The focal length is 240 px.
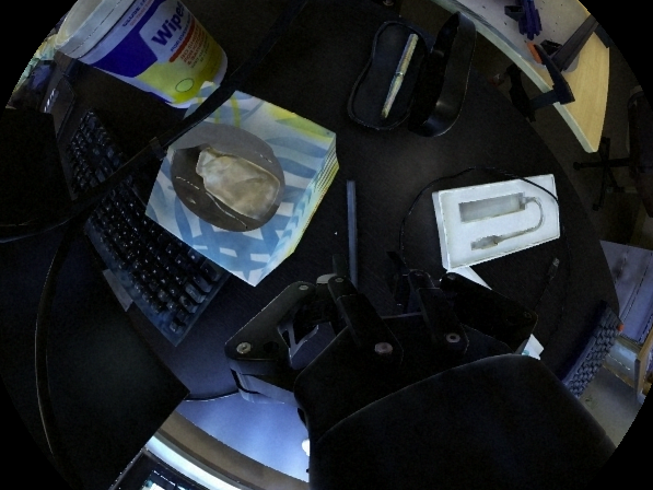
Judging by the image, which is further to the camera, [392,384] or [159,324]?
[159,324]

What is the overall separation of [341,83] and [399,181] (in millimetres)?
139

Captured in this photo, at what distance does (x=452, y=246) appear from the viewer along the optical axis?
252 mm

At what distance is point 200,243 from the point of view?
0.499ft

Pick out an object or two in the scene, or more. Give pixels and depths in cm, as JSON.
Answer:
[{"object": "stylus", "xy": [354, 256], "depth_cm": 26.9}, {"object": "keyboard", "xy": [570, 374], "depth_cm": 25.9}, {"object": "glasses case", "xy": [434, 84], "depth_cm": 22.0}, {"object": "white open box tray", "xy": [513, 206], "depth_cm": 25.2}, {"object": "tissue box", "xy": [307, 142], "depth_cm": 13.9}, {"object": "office chair", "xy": [583, 164], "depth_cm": 76.6}]

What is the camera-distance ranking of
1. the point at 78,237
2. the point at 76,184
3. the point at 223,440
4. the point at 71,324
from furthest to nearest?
1. the point at 223,440
2. the point at 76,184
3. the point at 78,237
4. the point at 71,324

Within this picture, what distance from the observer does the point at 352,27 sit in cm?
23.1

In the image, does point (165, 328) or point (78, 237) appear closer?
point (78, 237)

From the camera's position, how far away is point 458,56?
15.6cm

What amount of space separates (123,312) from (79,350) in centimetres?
8.0

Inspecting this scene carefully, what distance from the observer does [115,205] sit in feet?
0.828

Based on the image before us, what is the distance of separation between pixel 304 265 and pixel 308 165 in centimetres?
16.1

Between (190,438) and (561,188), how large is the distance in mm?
909

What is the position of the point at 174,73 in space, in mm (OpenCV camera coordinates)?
(-163, -183, 177)

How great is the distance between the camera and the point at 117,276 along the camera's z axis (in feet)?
0.880

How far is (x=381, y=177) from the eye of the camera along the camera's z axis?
0.263 metres

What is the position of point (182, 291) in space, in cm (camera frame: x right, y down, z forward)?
(-18.4, 5.9, 26.8)

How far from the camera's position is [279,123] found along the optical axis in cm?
13.8
